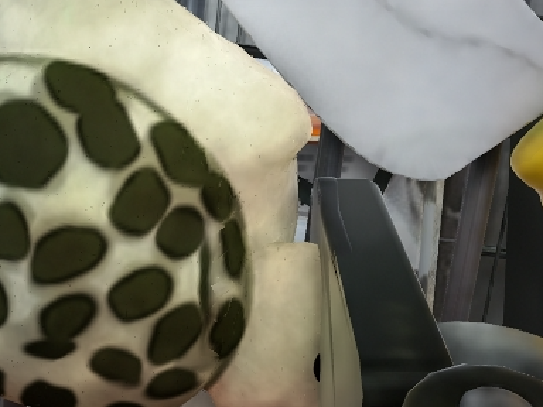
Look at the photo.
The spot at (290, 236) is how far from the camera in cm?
Looking through the camera, the spot at (290, 236) is about 8.6 centimeters away.
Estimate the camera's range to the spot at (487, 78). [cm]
The spot at (487, 78) is at a depth of 9.0 centimeters.
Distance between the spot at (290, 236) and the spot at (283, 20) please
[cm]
The distance from the spot at (290, 236) to the spot at (283, 20) is 2.6 centimeters.
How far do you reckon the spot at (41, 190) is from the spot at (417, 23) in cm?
The 3D distance between the spot at (41, 190) and the spot at (417, 23) comes to 4.6 centimeters.
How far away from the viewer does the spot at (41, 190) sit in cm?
The distance between the camera and the spot at (41, 190) comes out to 7.3 centimeters.
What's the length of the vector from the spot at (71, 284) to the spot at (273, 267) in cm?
The distance from the spot at (71, 284) to the spot at (273, 267) is 2.1 centimeters.
